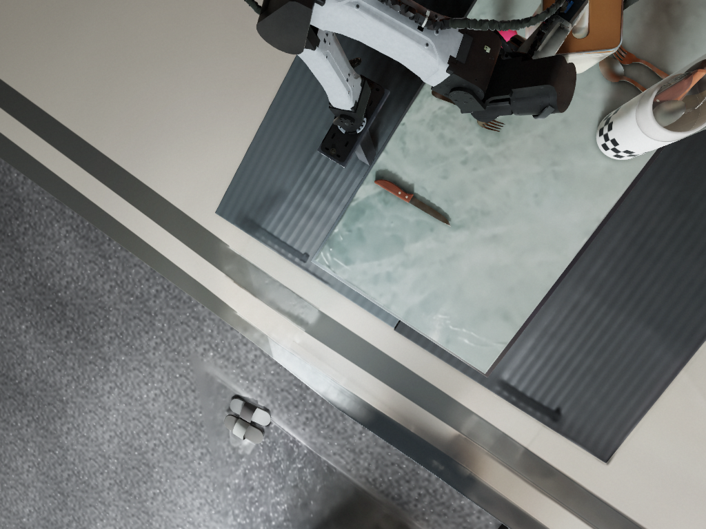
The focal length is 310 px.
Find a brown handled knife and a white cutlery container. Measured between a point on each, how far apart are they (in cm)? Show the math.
Brown handled knife: at (396, 191), depth ≈ 74.9 cm
White cutlery container: at (628, 137), depth ≈ 59.5 cm
Difference in the image plane ≈ 43.1 cm
Depth difference = 74.9 - 59.5 = 15.4 cm
Distance = √(difference in the image plane² + depth difference²) = √(43.1² + 15.4²) = 45.8 cm
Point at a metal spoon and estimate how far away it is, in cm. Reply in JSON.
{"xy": [617, 73], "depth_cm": 66.6}
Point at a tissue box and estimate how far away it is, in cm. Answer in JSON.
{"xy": [588, 63], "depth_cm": 52.4}
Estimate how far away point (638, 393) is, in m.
0.98
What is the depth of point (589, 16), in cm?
48.8
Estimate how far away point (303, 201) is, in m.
1.13
